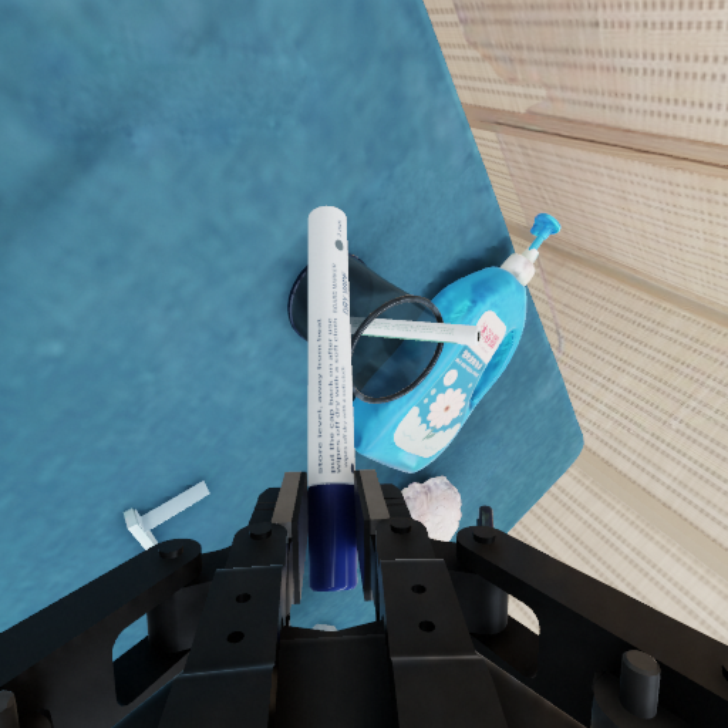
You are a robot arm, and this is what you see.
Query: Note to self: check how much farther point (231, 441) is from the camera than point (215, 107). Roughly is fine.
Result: 14 centimeters.
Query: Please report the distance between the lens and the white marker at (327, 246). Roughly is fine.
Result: 18 centimeters.
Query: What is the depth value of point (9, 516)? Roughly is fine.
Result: 35 centimeters.
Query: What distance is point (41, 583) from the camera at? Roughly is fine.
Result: 40 centimeters.
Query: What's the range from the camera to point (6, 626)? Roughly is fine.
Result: 40 centimeters.
